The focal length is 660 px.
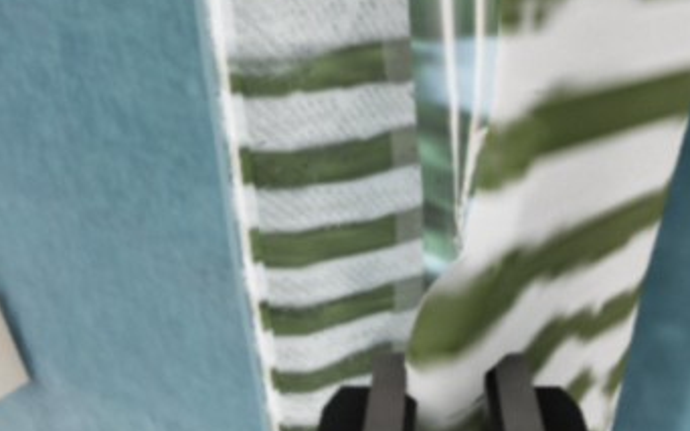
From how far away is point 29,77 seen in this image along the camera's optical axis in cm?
27.5

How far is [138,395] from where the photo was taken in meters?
0.33

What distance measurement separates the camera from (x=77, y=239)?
0.994 ft

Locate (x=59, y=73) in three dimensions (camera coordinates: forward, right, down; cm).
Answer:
(26.4, -10.1, -5.0)

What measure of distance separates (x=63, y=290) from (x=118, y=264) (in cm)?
5.1

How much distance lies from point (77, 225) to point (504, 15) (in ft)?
0.84

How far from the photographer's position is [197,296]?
27.2cm

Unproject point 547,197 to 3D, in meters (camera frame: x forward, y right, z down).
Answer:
(0.090, 0.028, -0.003)

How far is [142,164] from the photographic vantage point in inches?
10.15

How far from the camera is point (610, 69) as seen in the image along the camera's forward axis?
3.66 inches

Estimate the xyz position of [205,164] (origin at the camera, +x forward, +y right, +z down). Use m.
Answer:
(0.239, -0.046, -0.016)

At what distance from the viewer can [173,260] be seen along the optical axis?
0.27 m

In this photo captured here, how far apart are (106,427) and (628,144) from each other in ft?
1.10

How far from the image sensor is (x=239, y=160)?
0.497 ft

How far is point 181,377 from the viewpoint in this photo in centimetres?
30.3

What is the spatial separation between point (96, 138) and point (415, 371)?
213 millimetres
